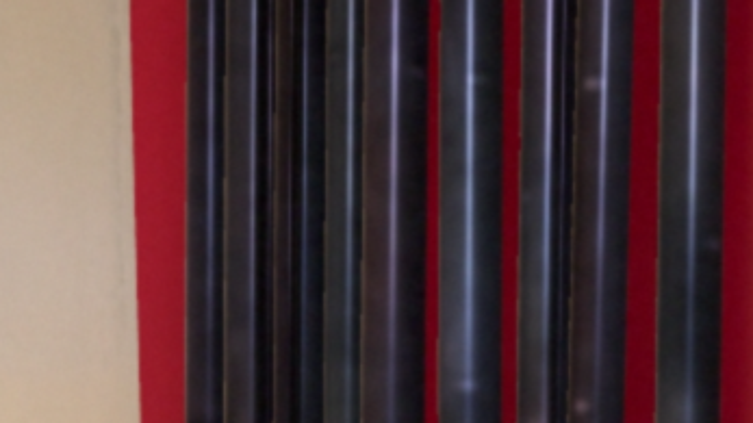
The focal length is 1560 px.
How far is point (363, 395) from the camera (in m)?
0.29
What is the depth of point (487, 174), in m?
0.28
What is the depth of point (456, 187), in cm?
28.0
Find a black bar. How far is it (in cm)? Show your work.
Pixel: (702, 222)
Edge pixels: (655, 362), (722, 363)
Size in pixels = sqrt((722 - 655)^2 + (363 - 362)^2) = 67 px
Real size: about 1.1 cm
Distance = focal length * real size / size in pixels = 1560 * 1.1 / 67 = 25.6 cm
